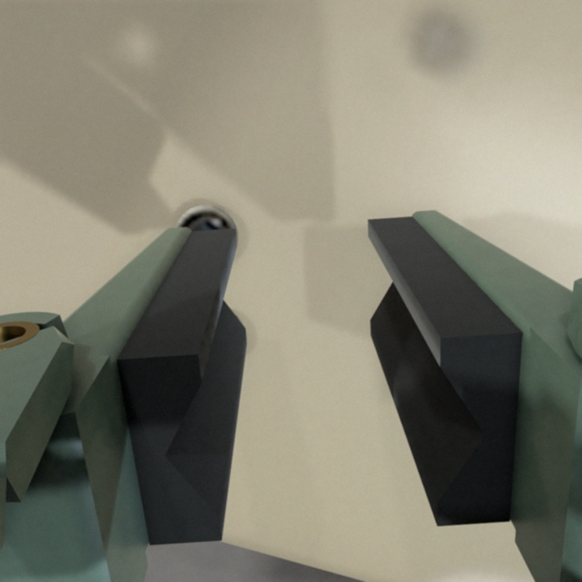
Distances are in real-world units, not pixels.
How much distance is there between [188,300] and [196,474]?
19mm

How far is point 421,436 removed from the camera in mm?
71

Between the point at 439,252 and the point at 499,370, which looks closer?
the point at 499,370

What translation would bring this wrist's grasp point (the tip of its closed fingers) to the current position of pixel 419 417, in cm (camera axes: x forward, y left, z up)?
(-3.1, -1.3, -1.6)

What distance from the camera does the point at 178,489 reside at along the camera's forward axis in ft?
0.198

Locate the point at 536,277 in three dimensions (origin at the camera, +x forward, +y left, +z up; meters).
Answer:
(0.066, -0.027, 0.002)

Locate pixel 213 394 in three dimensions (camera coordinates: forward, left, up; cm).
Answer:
(7.8, 1.0, -1.3)

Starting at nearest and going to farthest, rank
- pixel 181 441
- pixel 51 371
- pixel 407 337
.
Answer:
pixel 51 371
pixel 181 441
pixel 407 337

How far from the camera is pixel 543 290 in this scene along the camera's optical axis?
6.2 cm

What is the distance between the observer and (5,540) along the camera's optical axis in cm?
4.7

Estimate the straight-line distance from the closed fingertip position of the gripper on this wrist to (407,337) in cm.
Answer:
2.3

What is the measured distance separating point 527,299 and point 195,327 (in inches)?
1.31

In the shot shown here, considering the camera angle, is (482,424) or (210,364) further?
(210,364)

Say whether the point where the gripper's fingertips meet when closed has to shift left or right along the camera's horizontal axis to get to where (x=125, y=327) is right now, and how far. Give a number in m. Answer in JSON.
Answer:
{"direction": "left", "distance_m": 0.019}

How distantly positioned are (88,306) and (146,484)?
20mm

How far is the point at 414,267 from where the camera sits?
76 mm

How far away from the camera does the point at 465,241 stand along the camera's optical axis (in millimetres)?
82

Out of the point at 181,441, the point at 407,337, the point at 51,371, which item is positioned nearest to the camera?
the point at 51,371

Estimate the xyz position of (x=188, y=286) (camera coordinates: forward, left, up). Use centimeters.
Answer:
(7.4, 1.3, 0.1)

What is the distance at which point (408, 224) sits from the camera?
9.6 cm

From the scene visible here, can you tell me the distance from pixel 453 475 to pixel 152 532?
0.031 meters

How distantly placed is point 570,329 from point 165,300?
0.140 feet

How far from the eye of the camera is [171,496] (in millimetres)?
61

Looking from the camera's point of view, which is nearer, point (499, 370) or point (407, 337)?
point (499, 370)

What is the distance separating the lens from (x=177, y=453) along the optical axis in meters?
0.062

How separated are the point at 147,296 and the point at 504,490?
4.4 centimetres
